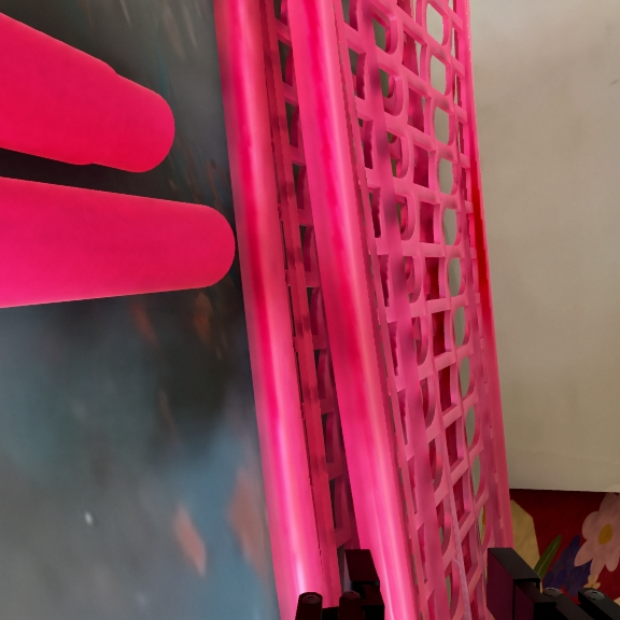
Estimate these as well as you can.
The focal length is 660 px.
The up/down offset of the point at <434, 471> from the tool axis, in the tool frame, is 3 centimetres down.
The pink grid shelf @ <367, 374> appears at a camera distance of 24 centimetres.
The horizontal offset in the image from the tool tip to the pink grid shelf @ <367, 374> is 1 centimetre left.
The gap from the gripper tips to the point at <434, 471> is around 24 centimetres.
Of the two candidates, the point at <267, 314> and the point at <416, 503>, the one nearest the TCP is the point at <416, 503>.
